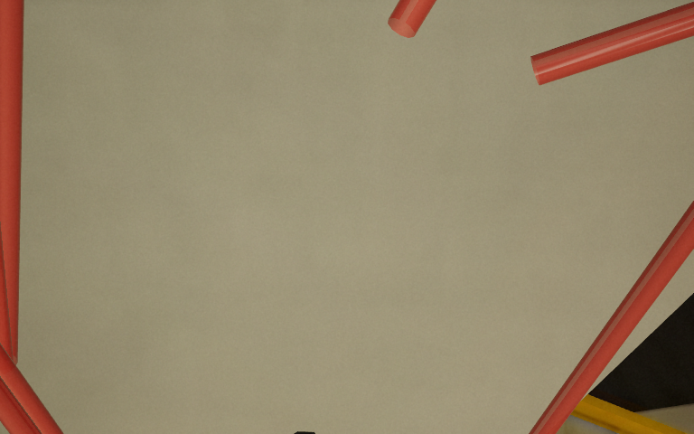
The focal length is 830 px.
Say the depth of the red rod seen at <403, 22>. (in mm)
Answer:
144mm
Say the depth of pixel <32, 72>. (in mm)
Answer:
166mm
Say the depth of pixel <581, 183>. (in mm)
Answer:
167mm
Say the depth of pixel <426, 426>. (in mm)
Answer:
223mm
Say the depth of pixel <239, 365>. (in mm)
Answer:
217mm
Say the depth of pixel <272, 110>. (in mm)
Answer:
165mm
